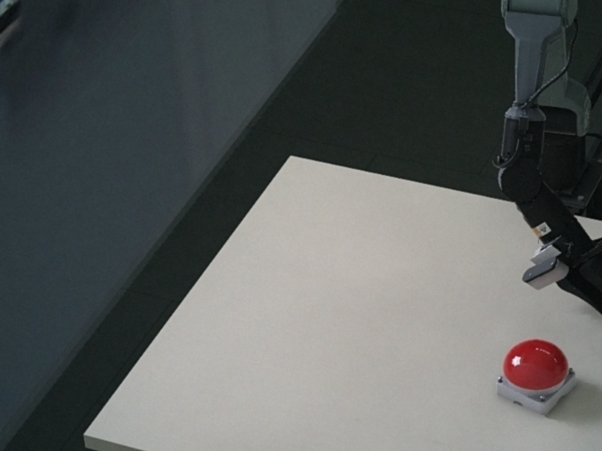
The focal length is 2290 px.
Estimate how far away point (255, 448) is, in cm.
312.5
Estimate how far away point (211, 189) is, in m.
4.872
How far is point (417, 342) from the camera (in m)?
3.283
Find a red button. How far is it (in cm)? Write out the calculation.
Position in the image: (543, 363)
Edge pixels: (503, 359), (570, 390)
Size in pixels = √((570 − 503)² + (390 − 359)²) = 74 px
Actual size ≈ 10.5 cm
Depth = focal length × actual size ÷ size in pixels = 2290 × 10.5 ÷ 74 = 324.9 cm
